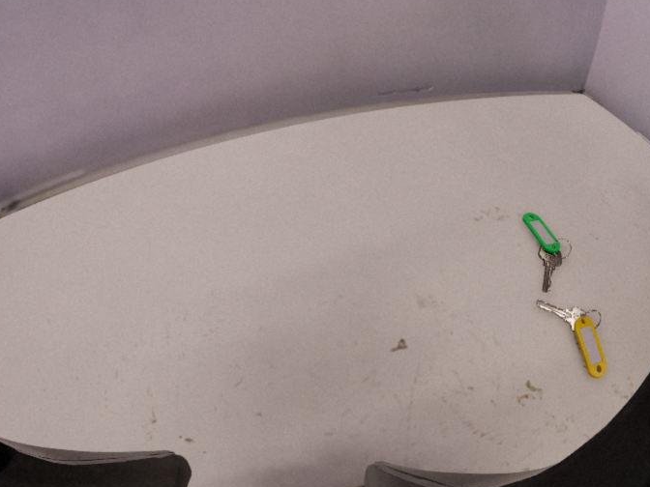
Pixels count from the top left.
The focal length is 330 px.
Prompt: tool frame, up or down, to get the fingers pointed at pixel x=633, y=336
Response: It's down.

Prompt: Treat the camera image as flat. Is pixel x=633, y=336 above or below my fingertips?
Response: Pixel x=633, y=336 appears above the fingertips in the camera image.

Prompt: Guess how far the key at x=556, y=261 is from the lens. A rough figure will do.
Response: Around 22 centimetres.

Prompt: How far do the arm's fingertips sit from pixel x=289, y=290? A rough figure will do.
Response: About 14 centimetres straight-line.

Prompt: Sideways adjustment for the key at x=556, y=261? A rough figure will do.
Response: For the key at x=556, y=261: 22 centimetres right.

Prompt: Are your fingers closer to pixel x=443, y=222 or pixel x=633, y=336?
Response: That would be pixel x=443, y=222.

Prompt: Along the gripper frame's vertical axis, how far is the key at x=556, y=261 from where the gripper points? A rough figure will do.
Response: About 3 centimetres up.

